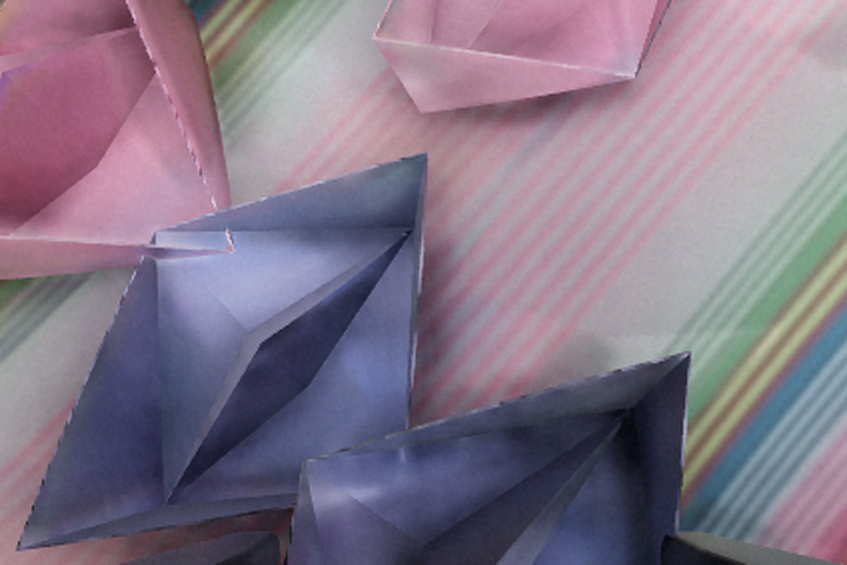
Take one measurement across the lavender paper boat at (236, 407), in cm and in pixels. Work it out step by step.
True size ≈ 4.4 cm
Edges: (187, 220), (265, 513)
Size in pixels = √((265 − 187)² + (513 − 220)²) = 303 px
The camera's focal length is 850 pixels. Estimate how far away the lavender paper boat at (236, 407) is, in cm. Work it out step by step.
Depth = focal length × true size / size in pixels = 850 × 4.4 / 303 = 12.3 cm
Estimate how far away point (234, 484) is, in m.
0.119
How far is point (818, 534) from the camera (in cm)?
12.4
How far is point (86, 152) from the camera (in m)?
0.126
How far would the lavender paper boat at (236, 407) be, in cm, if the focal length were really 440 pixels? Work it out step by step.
Depth = focal length × true size / size in pixels = 440 × 4.4 / 303 = 6.4 cm
